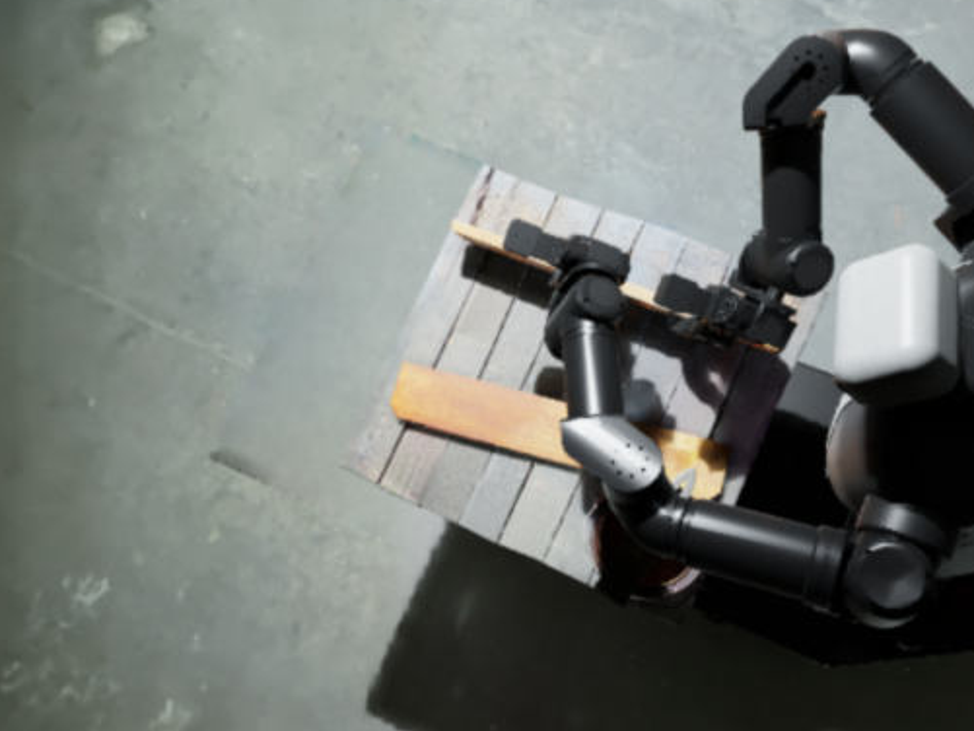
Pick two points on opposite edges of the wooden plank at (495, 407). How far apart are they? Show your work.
Actual span ≈ 9.9 cm
Edges: (486, 442), (501, 387)
Span in pixels = √((501 - 486)² + (442 - 387)²) = 57 px
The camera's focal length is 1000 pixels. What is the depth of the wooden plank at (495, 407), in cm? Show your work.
Distance = focal length · actual span / span in pixels = 1000 · 9.9 / 57 = 173.7 cm
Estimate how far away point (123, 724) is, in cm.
255.0
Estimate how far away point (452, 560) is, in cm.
249.6
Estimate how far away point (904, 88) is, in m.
1.153
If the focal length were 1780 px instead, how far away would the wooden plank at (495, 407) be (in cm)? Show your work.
Distance = focal length · actual span / span in pixels = 1780 · 9.9 / 57 = 309.2 cm
